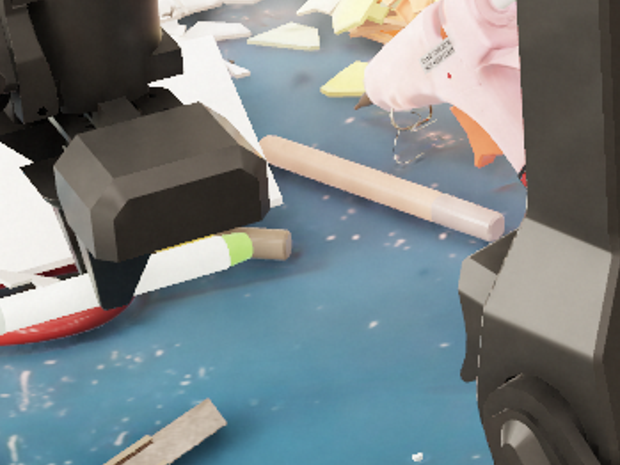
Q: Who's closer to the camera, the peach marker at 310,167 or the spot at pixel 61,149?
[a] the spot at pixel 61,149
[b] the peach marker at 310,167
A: a
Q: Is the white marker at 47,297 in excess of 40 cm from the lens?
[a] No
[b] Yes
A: b
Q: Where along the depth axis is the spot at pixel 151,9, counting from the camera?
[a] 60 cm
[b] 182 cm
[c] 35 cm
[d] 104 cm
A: d
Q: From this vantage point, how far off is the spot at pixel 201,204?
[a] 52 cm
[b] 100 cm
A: b
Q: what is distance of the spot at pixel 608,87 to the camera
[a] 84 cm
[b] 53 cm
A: a
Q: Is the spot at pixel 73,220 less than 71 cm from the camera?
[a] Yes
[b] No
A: b
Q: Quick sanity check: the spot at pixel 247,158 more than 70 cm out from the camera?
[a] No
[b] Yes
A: b
